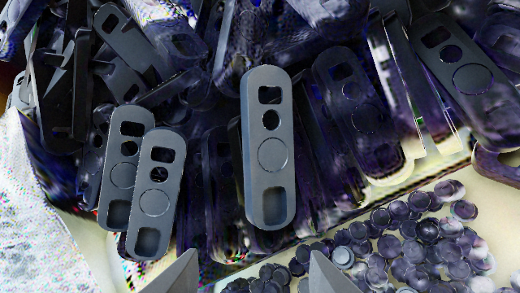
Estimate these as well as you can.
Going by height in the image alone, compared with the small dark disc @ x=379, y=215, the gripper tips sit lower.
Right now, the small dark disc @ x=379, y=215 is 9.8cm from the gripper tips.
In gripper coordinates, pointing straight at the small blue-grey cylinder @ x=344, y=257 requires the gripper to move down.
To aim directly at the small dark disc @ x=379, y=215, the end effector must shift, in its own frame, down.
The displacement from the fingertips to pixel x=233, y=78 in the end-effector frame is 1.4cm to the left, 5.1cm up and 9.5cm forward.
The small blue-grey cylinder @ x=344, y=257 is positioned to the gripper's right.
